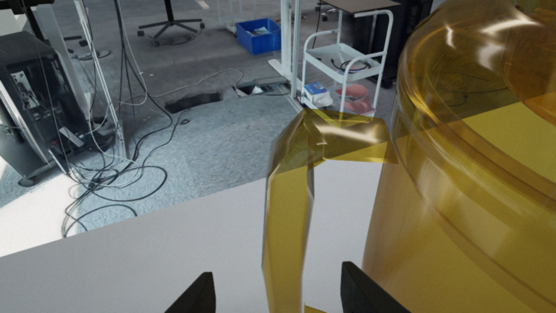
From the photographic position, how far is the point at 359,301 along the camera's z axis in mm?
86

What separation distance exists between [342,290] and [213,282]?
1.66 inches

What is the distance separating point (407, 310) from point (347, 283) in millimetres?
27

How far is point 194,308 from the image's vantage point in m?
0.09

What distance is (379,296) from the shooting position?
8.1 cm

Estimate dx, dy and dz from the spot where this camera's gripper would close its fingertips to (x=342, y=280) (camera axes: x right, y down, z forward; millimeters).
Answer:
(21, -2, -4)

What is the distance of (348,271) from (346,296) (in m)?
0.01

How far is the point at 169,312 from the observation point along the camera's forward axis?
0.08m

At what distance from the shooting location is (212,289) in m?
0.11

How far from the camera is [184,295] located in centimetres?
9.0

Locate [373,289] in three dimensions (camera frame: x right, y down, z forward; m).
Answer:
(0.024, 0.034, 0.084)

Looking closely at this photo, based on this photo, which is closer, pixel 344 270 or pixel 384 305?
pixel 384 305

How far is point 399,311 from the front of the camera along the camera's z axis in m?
0.07

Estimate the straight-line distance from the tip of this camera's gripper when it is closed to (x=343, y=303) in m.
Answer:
0.02

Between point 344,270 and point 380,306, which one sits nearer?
point 380,306

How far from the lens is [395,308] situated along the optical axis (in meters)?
0.07

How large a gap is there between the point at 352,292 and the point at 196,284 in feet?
0.15

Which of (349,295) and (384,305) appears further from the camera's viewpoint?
(349,295)

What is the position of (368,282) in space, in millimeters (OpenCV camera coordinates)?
(24, 34, 89)

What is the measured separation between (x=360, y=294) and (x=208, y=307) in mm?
46

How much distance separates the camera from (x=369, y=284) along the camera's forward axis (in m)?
0.09

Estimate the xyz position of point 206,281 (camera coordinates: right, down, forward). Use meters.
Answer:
(-0.021, 0.037, 0.100)

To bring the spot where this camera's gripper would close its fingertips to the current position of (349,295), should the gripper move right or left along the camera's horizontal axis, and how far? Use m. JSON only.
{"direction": "right", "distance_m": 0.021}
